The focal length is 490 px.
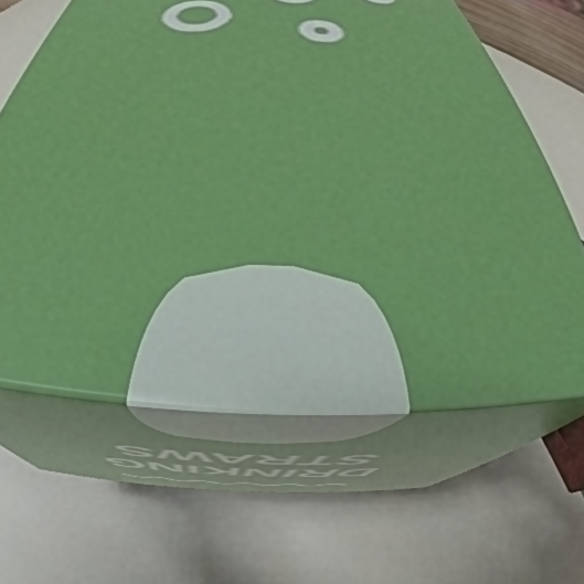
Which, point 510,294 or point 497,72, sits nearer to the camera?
point 510,294

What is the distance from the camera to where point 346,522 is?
3.96 inches

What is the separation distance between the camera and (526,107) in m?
0.18

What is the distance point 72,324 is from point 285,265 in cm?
2.0

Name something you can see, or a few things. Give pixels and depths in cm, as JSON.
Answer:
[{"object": "green package", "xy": [197, 243], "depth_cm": 4.6}]

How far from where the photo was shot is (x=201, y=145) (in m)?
0.05

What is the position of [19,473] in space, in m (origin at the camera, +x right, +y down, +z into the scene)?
(-0.062, 0.045, 0.098)

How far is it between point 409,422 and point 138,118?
0.149 feet

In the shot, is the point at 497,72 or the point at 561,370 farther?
the point at 497,72

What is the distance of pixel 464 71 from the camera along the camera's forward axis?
0.07 metres

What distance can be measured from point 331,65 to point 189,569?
99 mm

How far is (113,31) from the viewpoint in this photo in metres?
0.07

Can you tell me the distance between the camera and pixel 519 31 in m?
0.25

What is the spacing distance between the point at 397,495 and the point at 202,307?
8.4 centimetres

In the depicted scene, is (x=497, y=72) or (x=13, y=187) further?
(x=497, y=72)

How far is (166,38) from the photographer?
64mm

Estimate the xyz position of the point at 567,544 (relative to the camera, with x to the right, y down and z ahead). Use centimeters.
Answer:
(7.0, 6.4, 9.9)

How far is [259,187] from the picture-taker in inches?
1.98
